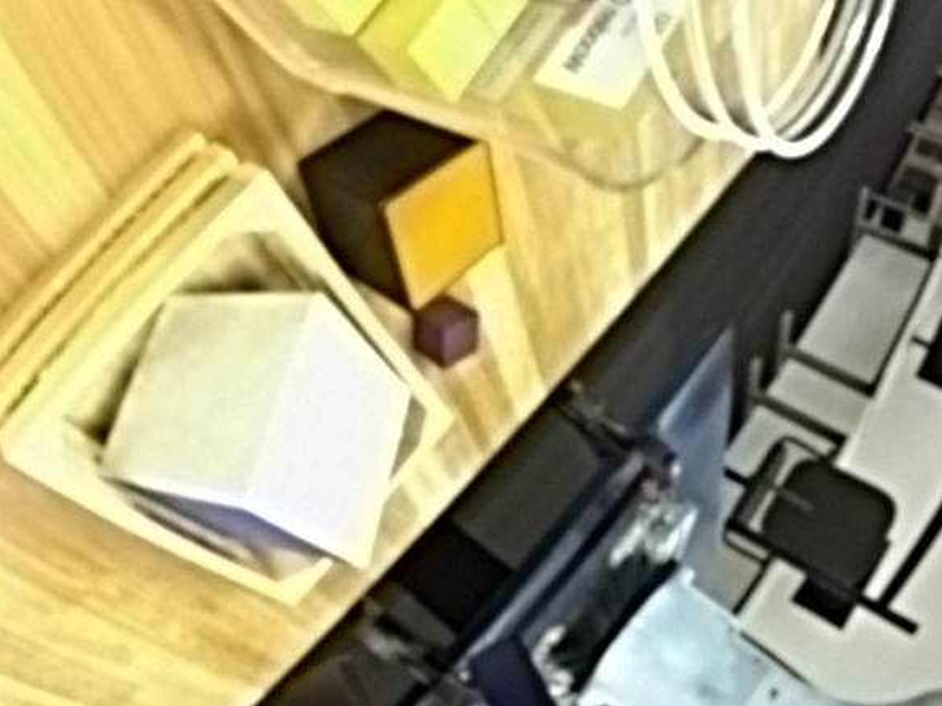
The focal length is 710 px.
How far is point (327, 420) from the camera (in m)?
0.217
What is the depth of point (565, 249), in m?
0.440
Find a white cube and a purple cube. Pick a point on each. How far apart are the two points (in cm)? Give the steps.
White cube: pixel (293, 387), depth ≈ 20.1 cm
Purple cube: pixel (443, 321), depth ≈ 34.5 cm
Offset in the image plane ≈ 3.5 cm
Depth offset = 34.5 − 20.1 = 14.4 cm
Total distance = √(offset in the image plane² + depth offset²) = √(3.5² + 14.4²) = 14.8 cm
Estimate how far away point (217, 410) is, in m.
0.202
